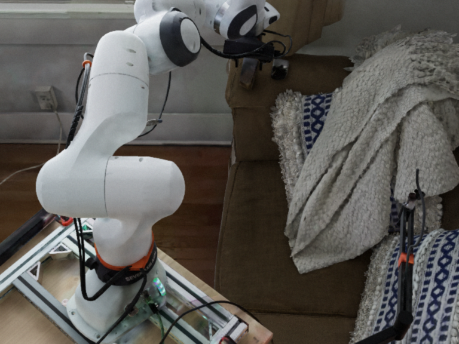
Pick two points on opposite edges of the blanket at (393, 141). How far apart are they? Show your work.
Actual size ≈ 70.3 cm
Edges: (345, 260), (440, 29)
Size in the image = sqrt((440 - 345)^2 + (260 - 29)^2) = 250 px
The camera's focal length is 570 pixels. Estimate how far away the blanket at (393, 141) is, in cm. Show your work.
Depth = focal length * actual size / size in the image = 570 * 70.3 / 250 = 160.3 cm
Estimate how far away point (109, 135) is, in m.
0.996
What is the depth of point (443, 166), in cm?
146.8
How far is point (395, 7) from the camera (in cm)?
202.2
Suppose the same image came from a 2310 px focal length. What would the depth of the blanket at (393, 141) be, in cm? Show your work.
Depth = focal length * actual size / size in the image = 2310 * 70.3 / 250 = 649.6 cm
